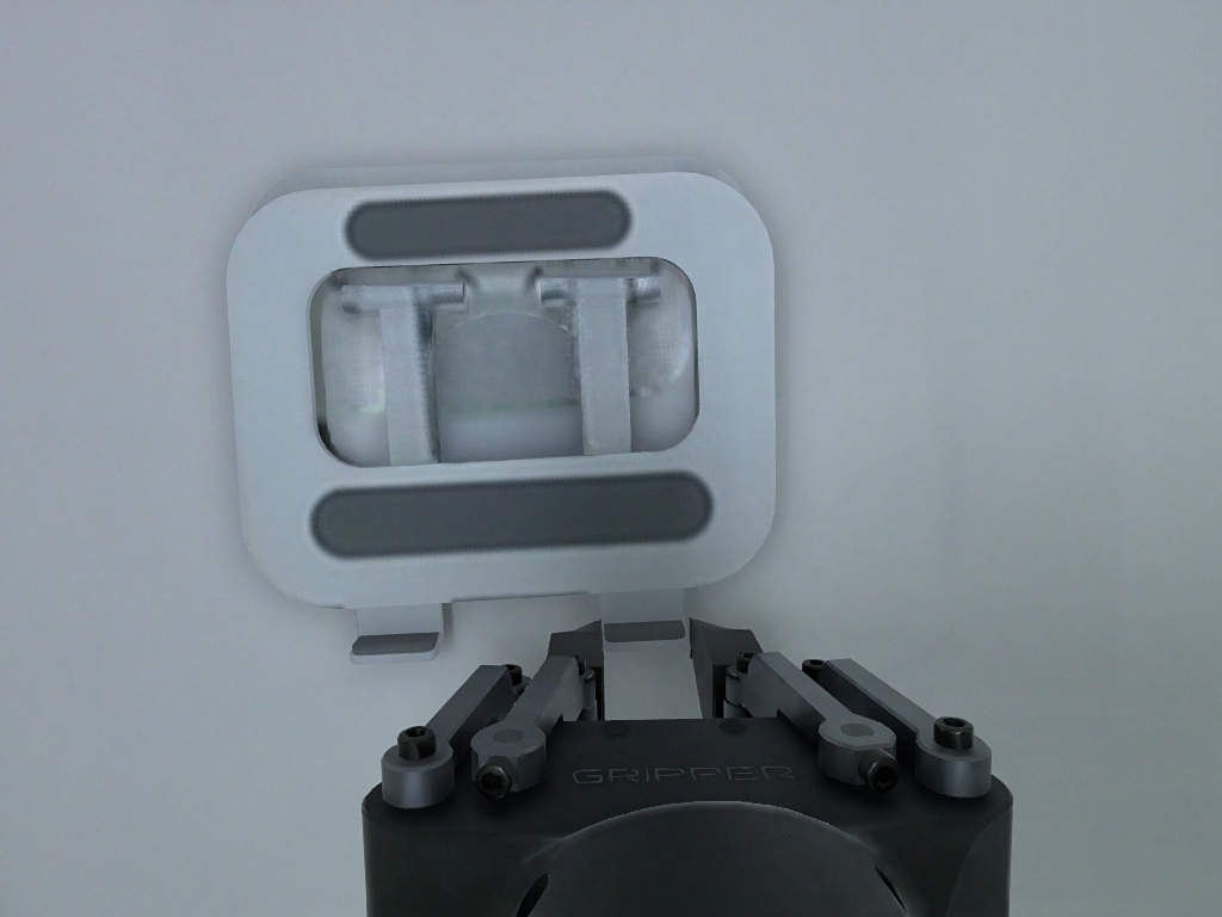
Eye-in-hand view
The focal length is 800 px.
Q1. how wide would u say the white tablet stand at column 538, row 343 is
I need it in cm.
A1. 15.2

